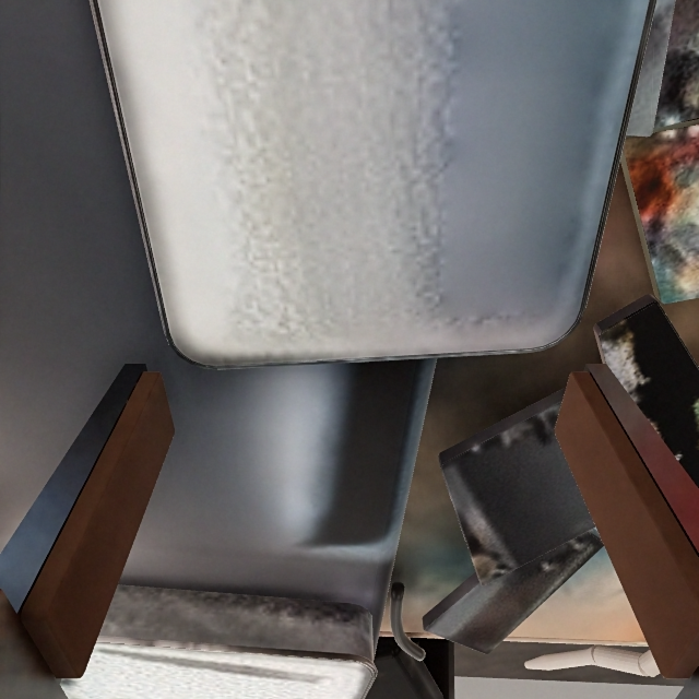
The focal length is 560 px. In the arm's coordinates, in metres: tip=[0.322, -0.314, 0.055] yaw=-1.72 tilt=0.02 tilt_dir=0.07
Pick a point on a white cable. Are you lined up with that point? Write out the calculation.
White cable: pixel (576, 658)
Where the gripper would land: (364, 379)
Offset right in the picture ≈ 0.098 m
Offset up in the picture ≈ -0.186 m
Picture right, in the arm's axes = (cos(yaw), sin(yaw)) = (cos(-1.72), sin(-1.72)) = (-0.149, -0.989)
Picture up, in the arm's axes = (-sin(yaw), cos(yaw)) = (0.989, -0.149)
Move = offset right × picture right + offset up × picture up = 0.098 × (-0.149, -0.989) + (-0.186) × (0.989, -0.149) = (-0.199, -0.069) m
New position = tip + move = (0.322, -0.314) + (-0.199, -0.069) = (0.123, -0.383) m
Distance to move = √((-0.199)² + (-0.069)²) = 0.211 m
Lined up (within 0.02 m)? 0.211 ≥ 0.02, so no
